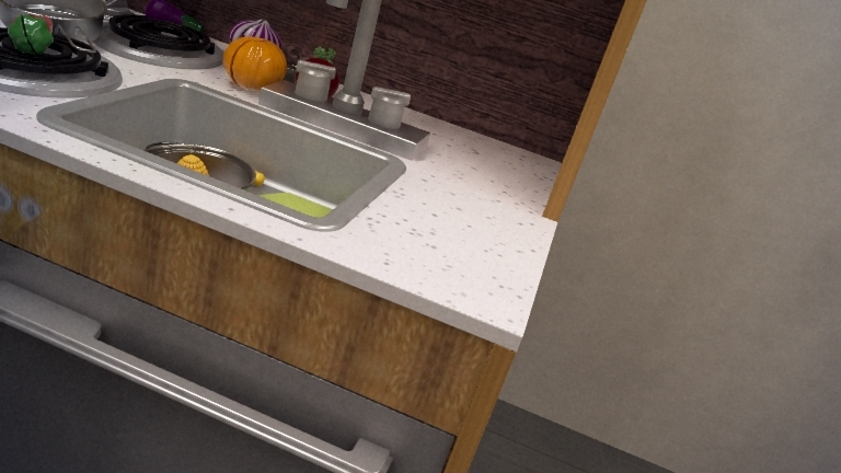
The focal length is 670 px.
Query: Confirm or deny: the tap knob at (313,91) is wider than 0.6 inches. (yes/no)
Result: yes
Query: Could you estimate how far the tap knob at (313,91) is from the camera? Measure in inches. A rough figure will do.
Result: 26 inches
